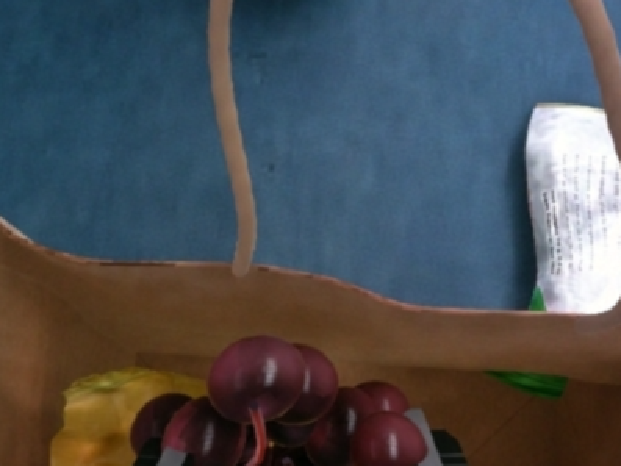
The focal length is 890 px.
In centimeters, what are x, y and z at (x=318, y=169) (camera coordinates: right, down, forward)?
(0.4, -3.3, 46.6)

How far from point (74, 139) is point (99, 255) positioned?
6.4 centimetres

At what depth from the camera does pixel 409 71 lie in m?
0.480

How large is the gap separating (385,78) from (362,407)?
12.07 inches

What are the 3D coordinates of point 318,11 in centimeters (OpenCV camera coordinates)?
(0.4, -12.0, 48.7)

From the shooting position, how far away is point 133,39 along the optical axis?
0.481 metres

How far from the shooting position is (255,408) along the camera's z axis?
5.83 inches

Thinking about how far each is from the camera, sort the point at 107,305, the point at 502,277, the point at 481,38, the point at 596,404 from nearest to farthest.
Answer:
the point at 107,305, the point at 596,404, the point at 502,277, the point at 481,38

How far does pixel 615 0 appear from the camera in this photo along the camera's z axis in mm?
491

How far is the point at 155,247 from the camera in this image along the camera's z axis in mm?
455

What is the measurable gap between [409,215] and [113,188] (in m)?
0.153

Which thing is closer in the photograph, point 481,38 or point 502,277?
point 502,277

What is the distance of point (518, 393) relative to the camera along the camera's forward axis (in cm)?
44.0

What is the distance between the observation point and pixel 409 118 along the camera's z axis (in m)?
0.474

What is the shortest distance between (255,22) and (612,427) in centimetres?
27.5

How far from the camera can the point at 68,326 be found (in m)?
0.299

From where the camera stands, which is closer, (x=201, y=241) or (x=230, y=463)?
(x=230, y=463)
